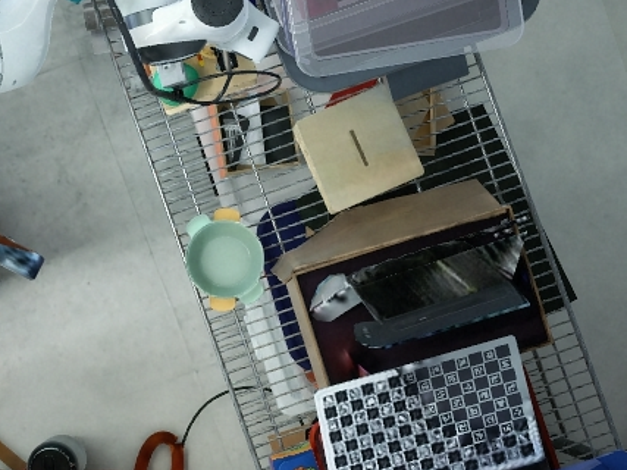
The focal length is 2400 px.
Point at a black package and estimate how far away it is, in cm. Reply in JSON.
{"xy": [485, 278], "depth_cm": 340.8}
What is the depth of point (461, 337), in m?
3.484
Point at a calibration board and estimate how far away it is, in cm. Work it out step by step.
Location: (376, 451)
Edge pixels: (324, 453), (530, 397)
Apparent size = √((530 − 324)² + (453 − 397)²) = 213 px
True size ≈ 30.0 cm
Depth = focal length × true size ÷ apparent size = 2400 × 30.0 ÷ 213 = 338.0 cm
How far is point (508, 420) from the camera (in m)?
3.338
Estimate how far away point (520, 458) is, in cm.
330.3
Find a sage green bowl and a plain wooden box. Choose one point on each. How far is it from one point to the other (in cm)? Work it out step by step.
Sage green bowl: at (212, 251), depth ≈ 365.8 cm
Plain wooden box: at (376, 147), depth ≈ 358.4 cm
Gap in the image plane ≈ 29.1 cm
Depth gap = 365.8 − 358.4 = 7.4 cm
Distance = √(gap in the image plane² + depth gap²) = √(29.1² + 7.4²) = 30.0 cm
